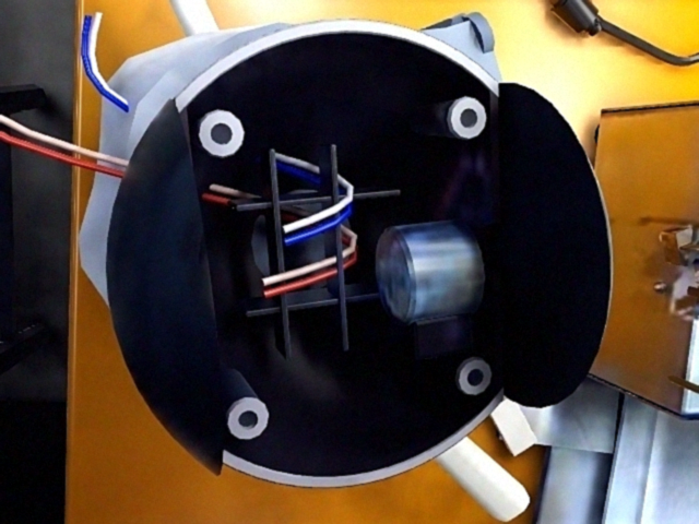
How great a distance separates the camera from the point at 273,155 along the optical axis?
0.166 metres

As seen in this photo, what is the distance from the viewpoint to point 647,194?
0.979 ft

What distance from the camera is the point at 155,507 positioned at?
29.6 centimetres

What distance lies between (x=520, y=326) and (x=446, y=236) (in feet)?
0.089

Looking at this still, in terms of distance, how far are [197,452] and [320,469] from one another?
0.044m

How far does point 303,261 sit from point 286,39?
73 millimetres

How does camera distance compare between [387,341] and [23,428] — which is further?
[23,428]

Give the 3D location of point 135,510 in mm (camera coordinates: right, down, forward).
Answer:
(-88, 103, 294)

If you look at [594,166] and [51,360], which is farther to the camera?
[51,360]

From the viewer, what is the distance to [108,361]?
28.2 cm

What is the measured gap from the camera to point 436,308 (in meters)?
0.162

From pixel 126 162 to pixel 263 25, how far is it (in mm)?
54

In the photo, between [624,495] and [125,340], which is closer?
[125,340]

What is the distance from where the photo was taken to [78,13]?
0.261m

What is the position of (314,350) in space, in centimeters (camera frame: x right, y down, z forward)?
(-1.0, 2.5, 19.7)

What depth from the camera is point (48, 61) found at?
934 mm

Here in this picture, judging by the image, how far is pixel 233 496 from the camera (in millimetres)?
306
